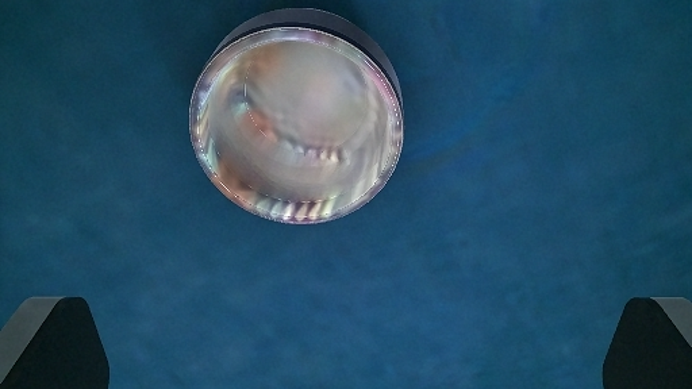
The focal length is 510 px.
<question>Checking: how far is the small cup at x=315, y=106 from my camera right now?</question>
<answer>The estimated depth of the small cup at x=315, y=106 from the camera is 17.5 cm.</answer>
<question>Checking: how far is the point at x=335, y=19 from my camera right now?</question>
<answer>The estimated depth of the point at x=335, y=19 from the camera is 14.2 cm.</answer>
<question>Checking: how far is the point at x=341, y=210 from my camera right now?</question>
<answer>The estimated depth of the point at x=341, y=210 from the camera is 15.8 cm.</answer>
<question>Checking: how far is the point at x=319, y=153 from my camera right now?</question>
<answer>The estimated depth of the point at x=319, y=153 from the camera is 18.3 cm.</answer>
